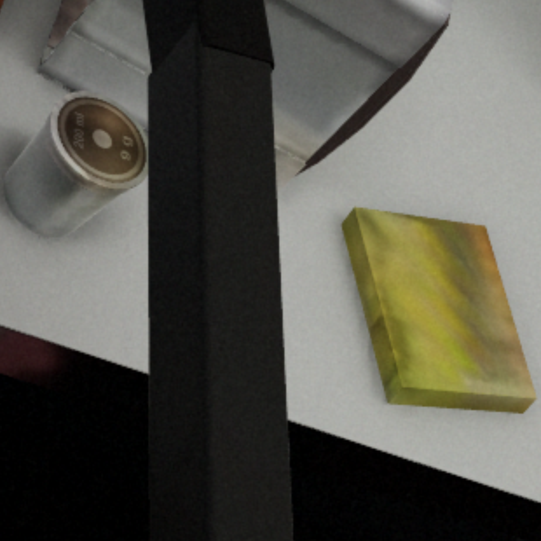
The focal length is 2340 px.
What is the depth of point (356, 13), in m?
0.934
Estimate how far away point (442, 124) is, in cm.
111.8
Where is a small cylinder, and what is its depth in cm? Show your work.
Pixel: (84, 166)
Edges: (19, 222), (128, 112)
Size in the image = sqrt((128 - 19)^2 + (222 - 112)^2) = 155 px
True size: about 6.1 cm
Depth = focal length * true size / size in the image = 2340 * 6.1 / 155 = 92.1 cm
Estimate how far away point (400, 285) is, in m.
1.019
